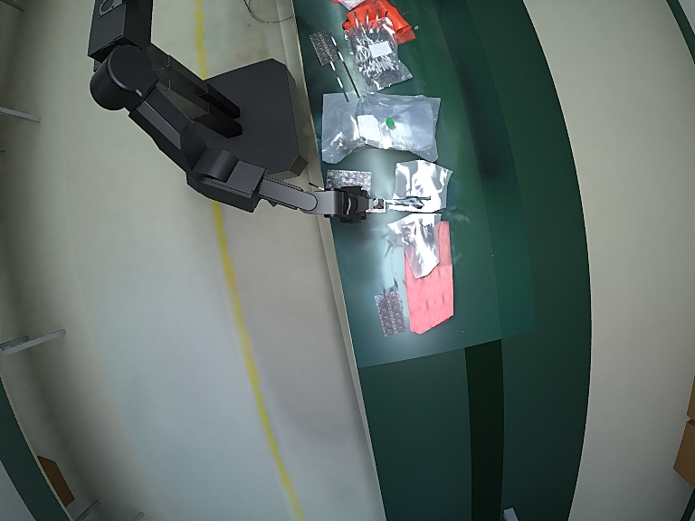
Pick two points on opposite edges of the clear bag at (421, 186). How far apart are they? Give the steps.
True size ≈ 15.6 cm
Edges: (395, 182), (447, 191)
Size in the image = √((447 - 395)² + (191 - 182)²) = 53 px
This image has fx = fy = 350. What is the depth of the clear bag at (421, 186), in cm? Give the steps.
Distance = focal length × true size / size in the image = 350 × 15.6 / 53 = 103.0 cm
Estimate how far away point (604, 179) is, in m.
1.63
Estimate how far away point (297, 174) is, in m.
1.71
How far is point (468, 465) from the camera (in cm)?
107.5
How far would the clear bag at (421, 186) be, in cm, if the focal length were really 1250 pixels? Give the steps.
Distance = focal length × true size / size in the image = 1250 × 15.6 / 53 = 367.9 cm
